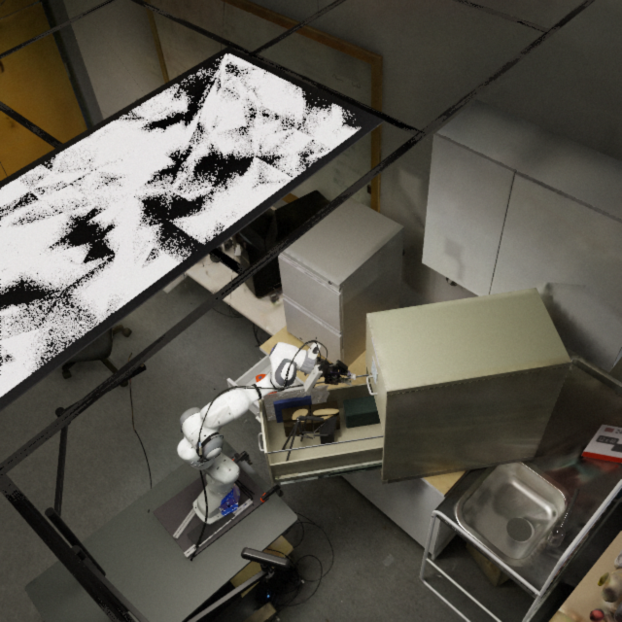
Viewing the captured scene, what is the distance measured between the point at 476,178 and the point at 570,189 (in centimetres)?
37.8

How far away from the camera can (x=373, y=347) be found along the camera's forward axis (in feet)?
9.042

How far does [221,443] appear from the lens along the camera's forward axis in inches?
105.72

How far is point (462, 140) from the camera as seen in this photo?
2.787m

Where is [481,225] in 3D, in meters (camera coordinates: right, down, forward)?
(0.721, -0.359, 2.952)

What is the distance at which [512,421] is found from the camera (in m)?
2.904

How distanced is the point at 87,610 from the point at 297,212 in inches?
91.27

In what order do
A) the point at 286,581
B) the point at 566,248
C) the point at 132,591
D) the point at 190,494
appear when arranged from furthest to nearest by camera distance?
the point at 286,581
the point at 190,494
the point at 132,591
the point at 566,248

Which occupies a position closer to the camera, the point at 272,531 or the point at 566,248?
the point at 566,248

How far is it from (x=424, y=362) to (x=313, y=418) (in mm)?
614

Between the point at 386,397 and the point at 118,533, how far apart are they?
4.913ft

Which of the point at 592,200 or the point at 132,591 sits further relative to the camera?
the point at 132,591

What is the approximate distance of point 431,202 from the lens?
3.082 metres

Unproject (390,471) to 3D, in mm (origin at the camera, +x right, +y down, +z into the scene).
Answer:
(351, 712, 3092)

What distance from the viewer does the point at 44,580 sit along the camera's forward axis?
3.105m

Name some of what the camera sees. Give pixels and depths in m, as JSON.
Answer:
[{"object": "beige filing cabinet", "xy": [462, 407], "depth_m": 2.757}, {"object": "cupboard door", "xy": [479, 207], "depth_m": 2.892}]

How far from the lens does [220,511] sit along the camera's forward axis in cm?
316.3

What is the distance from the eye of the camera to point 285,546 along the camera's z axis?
3806 millimetres
